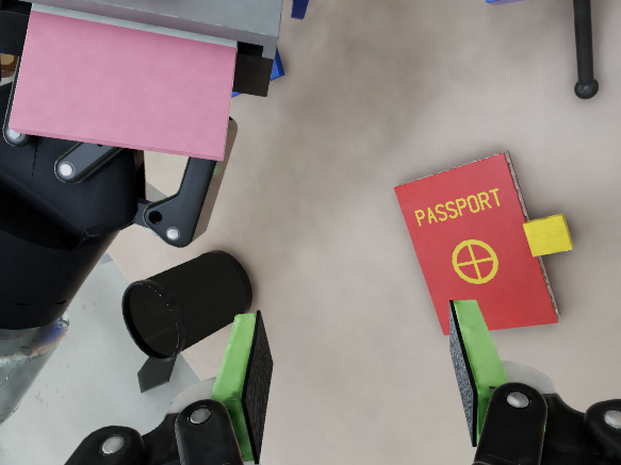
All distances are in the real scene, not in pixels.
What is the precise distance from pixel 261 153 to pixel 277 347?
202 mm

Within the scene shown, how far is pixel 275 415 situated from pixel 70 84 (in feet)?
1.59

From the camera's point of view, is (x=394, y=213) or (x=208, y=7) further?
(x=394, y=213)

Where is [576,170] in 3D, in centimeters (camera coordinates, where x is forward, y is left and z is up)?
(32.5, -17.6, 4.1)

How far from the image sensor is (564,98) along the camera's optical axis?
1.043 ft

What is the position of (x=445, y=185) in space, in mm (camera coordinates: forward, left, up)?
(366, -99, 34)

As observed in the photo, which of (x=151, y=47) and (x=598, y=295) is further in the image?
(x=598, y=295)

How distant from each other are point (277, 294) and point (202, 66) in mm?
375

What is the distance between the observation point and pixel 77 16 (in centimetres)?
15.1

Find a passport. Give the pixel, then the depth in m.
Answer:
(496,242), 0.355 m

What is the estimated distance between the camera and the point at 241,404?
4.97 inches

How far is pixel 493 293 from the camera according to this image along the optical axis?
36.7 centimetres

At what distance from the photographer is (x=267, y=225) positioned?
0.49m

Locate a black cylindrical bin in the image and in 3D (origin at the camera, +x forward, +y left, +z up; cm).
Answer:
(178, 322), at (45.4, 11.6, -8.0)

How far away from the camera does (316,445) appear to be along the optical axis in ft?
1.77

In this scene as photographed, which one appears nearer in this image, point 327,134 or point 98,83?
point 98,83

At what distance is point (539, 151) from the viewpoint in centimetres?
33.5

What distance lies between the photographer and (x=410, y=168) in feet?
1.29

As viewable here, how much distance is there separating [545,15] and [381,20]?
116 millimetres
